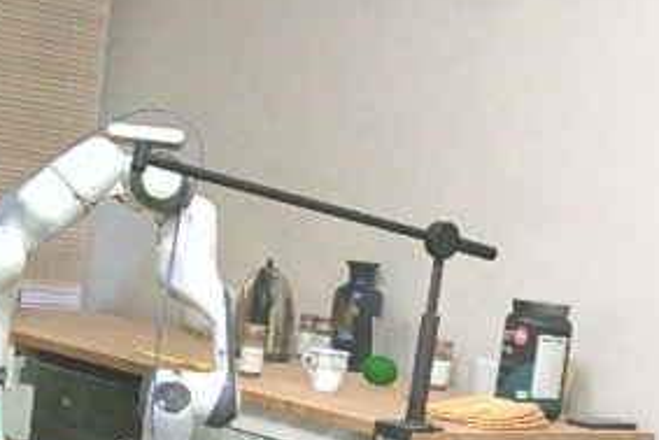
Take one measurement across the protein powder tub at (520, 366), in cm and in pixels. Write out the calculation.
Physical size ~ 13.4 cm
Edge pixels: (498, 361), (567, 371)
Size in pixels = sqrt((567 - 498)**2 + (371 - 361)**2) = 70 px
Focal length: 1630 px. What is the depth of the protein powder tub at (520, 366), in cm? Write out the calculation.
Depth = focal length * physical size / size in pixels = 1630 * 13.4 / 70 = 312.0 cm
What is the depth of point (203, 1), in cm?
437.7
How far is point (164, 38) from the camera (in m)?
4.518
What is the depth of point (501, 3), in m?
3.544
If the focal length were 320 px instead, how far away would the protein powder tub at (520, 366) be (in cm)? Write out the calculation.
Depth = focal length * physical size / size in pixels = 320 * 13.4 / 70 = 61.3 cm
